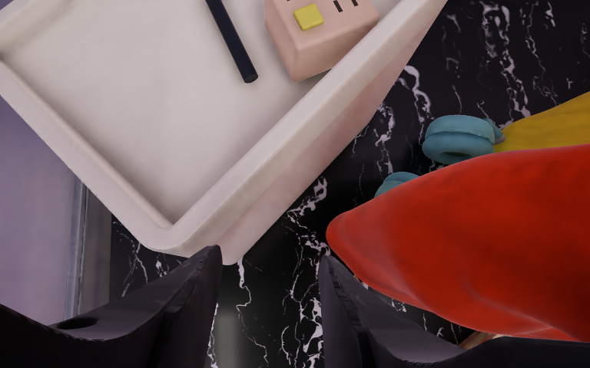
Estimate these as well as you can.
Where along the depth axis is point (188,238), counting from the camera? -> 18.7 cm
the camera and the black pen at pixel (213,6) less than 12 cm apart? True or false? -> false
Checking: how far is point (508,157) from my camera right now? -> 16.6 cm
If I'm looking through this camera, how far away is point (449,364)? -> 4.5 cm
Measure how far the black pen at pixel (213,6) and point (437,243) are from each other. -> 20.1 cm
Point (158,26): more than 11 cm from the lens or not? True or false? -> true
